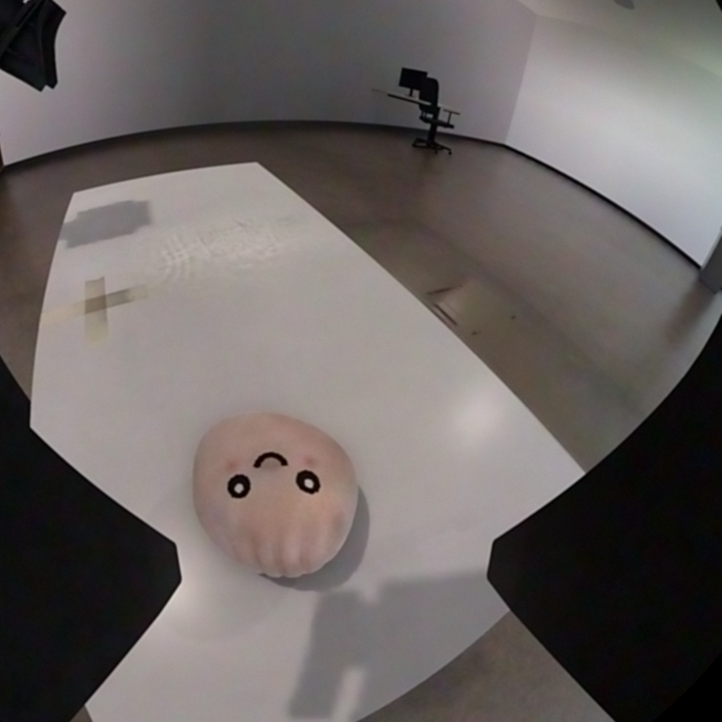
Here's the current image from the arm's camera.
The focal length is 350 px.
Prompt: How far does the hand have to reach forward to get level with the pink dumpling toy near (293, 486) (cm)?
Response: 7.6 cm

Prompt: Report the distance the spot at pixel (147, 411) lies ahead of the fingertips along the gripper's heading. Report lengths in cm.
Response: 16.8 cm

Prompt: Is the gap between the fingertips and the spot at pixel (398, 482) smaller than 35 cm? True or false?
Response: True

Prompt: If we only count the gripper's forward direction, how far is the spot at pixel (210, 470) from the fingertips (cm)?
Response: 8.3 cm

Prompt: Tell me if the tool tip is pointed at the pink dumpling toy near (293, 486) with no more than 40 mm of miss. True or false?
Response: True

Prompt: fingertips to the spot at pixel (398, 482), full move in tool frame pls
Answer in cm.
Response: Right 4.6 cm, then down 3.5 cm, then forward 15.8 cm

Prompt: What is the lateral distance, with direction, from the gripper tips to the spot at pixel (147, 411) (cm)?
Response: Left 13.5 cm

